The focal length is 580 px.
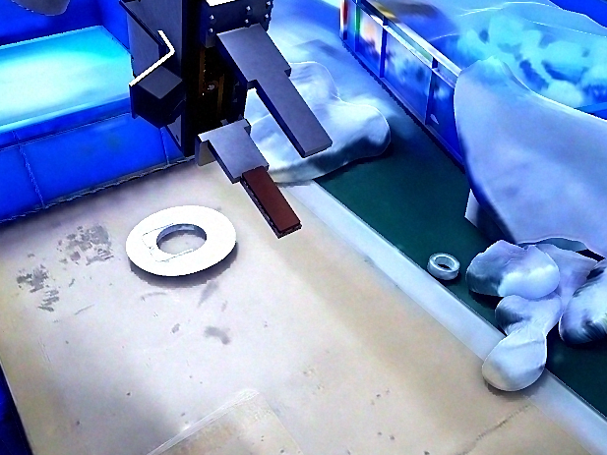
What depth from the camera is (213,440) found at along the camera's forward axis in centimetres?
49.2

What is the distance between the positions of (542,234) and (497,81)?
18.7 cm

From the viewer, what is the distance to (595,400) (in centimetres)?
53.1

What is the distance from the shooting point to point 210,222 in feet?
2.351

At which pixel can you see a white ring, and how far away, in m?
(212, 248), 0.680 m

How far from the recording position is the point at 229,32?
30.0cm

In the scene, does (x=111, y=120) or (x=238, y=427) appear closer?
(x=238, y=427)

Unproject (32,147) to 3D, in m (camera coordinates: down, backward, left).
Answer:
(-0.096, -0.713, 0.327)

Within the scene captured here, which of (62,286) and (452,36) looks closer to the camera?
(62,286)

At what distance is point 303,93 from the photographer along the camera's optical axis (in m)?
0.887

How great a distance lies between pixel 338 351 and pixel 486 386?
14.6cm

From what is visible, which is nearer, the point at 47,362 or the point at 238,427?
the point at 238,427

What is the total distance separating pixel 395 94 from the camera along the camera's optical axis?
3.226ft

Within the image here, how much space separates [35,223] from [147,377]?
30.7 centimetres

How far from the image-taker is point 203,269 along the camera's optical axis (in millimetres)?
674

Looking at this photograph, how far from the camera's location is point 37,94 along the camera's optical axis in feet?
3.330

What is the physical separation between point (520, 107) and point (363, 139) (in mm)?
259

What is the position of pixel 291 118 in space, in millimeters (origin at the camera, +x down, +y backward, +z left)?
(-53, -283, 6)
